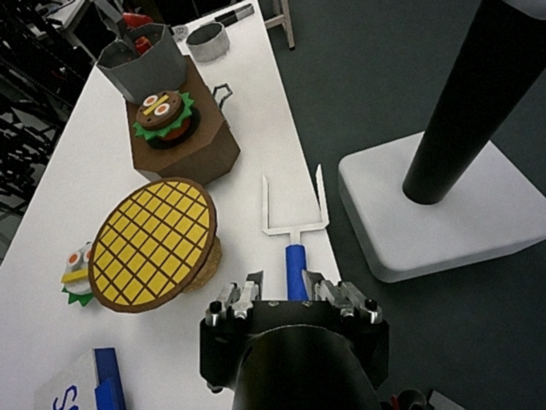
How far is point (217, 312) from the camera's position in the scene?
111mm

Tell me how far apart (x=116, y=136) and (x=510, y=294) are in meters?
1.305

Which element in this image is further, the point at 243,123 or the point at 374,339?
the point at 243,123

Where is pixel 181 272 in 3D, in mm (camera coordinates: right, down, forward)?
(-92, 68, 229)

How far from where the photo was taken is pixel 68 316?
0.344 meters

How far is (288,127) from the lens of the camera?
0.417 metres

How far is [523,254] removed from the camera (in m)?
0.832

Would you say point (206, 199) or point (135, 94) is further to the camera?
point (135, 94)

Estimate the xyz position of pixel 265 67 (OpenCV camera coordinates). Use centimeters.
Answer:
(-1.7, -31.8, 52.9)

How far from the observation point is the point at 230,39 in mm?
636

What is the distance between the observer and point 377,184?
82.5cm

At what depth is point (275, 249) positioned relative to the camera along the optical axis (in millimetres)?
313

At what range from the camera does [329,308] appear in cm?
12.7

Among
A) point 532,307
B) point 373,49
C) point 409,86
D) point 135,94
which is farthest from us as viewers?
point 373,49

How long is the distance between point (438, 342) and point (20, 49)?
6.667 feet

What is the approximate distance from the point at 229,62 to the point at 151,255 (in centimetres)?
53.0

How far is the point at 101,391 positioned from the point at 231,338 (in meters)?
0.263
